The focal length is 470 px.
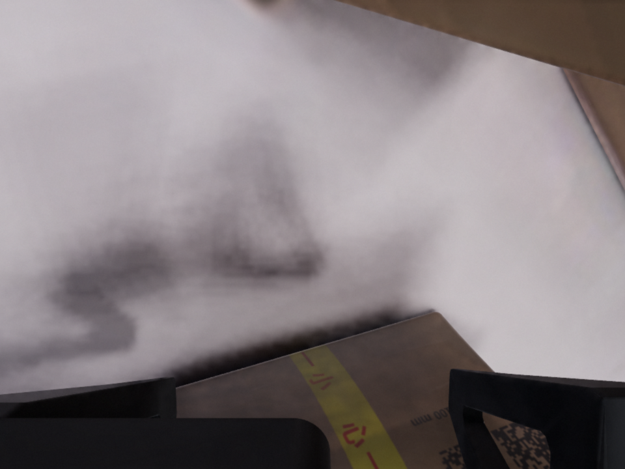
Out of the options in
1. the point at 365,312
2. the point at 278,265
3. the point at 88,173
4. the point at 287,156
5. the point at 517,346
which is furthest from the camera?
the point at 517,346

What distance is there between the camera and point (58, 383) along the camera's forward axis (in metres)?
0.168

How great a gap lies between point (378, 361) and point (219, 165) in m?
0.110

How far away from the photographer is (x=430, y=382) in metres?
0.194

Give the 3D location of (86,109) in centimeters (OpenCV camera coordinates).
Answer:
(-6.1, -3.4, 12.7)

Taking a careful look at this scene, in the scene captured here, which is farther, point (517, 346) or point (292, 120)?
point (517, 346)

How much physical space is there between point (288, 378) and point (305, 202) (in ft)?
0.244

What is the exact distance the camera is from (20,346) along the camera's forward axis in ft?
0.506

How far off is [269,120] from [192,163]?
0.091 ft

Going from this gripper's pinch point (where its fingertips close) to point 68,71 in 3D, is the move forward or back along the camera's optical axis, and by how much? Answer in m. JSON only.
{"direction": "back", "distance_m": 0.031}

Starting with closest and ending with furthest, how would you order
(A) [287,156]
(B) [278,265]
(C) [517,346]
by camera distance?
1. (A) [287,156]
2. (B) [278,265]
3. (C) [517,346]

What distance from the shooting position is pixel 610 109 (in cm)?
19.1

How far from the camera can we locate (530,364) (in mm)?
324

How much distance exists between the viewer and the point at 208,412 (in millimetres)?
178

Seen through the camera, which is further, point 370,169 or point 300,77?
point 370,169

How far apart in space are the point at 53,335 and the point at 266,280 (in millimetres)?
75

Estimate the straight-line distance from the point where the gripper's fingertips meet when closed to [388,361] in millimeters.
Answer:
61

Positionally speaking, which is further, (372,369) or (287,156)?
(372,369)

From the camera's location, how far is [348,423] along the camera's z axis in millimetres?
173

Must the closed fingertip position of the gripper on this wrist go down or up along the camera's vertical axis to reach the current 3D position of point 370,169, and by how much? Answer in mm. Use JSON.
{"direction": "up", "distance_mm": 76}

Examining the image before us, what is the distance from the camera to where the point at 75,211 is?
5.49 inches

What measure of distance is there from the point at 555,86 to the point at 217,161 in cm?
14.6

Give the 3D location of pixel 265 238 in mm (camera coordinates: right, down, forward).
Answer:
(-17, 1, 173)

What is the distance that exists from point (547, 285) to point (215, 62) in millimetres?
235

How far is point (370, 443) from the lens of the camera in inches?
6.54

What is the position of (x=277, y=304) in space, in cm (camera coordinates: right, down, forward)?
(-1.5, 2.9, 19.3)

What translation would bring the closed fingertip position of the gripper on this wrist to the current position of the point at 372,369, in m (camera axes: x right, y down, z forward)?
(0.026, 0.006, 0.046)
